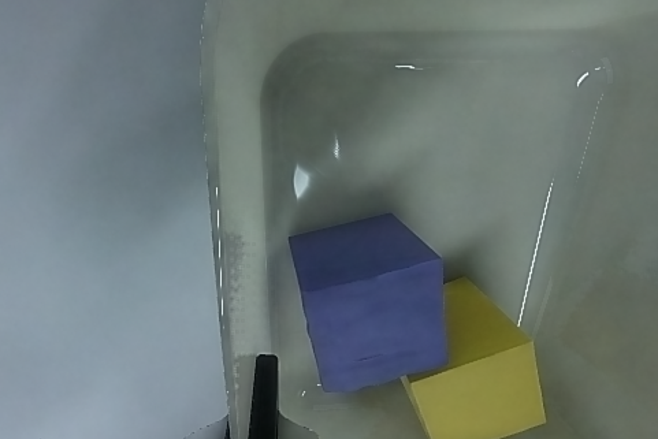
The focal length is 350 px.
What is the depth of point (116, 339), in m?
0.255
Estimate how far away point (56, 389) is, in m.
0.270
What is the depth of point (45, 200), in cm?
21.3
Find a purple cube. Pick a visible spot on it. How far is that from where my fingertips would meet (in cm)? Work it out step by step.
Where the fingertips would meet: at (259, 378), depth ≈ 12.8 cm
Purple cube: at (360, 268), depth ≈ 15.3 cm
Ahead = object depth - fingertip depth = 15.3 - 12.8 = 2.5 cm
Right of the fingertips ≈ 4.1 cm
Down from the fingertips ≈ -3.6 cm
Distance = √(ahead² + right² + down²) = √(2.5² + 4.1² + (-3.6)²) = 6.0 cm
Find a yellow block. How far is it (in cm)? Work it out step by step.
Pixel: (453, 420)
Opposite edges: (403, 383), (533, 340)
Size in the image = √((533 - 403)² + (383 - 340)²) = 137 px
True size ≈ 6.4 cm
Distance from the camera = focal length × true size / size in the image = 350 × 6.4 / 137 = 16.4 cm
